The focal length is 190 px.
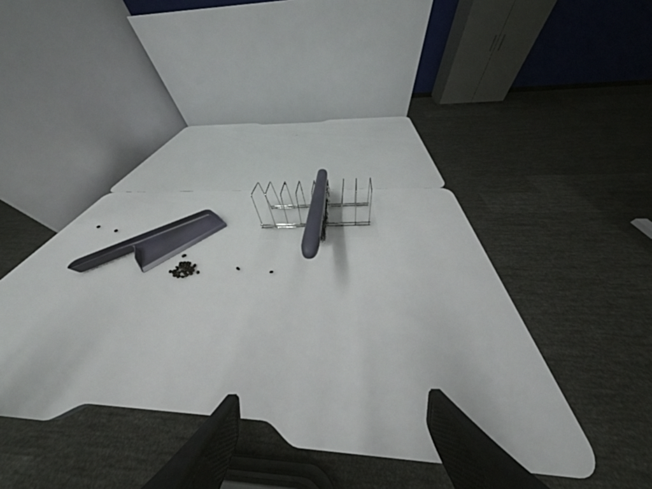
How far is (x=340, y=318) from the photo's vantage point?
383mm

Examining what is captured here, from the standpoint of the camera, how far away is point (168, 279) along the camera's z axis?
0.47m

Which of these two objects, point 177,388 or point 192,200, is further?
point 192,200

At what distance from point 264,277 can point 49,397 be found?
0.39 meters

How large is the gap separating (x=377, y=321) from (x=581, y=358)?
130.7cm

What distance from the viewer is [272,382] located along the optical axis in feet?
1.07

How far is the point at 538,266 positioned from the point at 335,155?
58.12 inches

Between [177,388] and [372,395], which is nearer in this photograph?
[372,395]

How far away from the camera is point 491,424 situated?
278mm

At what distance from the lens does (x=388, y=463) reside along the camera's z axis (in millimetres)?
757

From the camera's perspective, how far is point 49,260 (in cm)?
52.7

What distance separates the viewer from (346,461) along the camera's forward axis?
76.7cm

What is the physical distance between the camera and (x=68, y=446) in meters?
0.85

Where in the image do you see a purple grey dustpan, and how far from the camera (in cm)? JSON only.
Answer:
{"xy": [154, 242], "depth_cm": 53.6}

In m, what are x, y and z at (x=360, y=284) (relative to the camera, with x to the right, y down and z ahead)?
(0.076, 0.087, 0.426)

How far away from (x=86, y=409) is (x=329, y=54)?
1.97 m

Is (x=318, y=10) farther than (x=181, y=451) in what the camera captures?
Yes

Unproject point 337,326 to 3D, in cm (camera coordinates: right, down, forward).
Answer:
(2.3, 15.8, 37.4)

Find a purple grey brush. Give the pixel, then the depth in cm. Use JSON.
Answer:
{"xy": [314, 223], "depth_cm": 33.8}
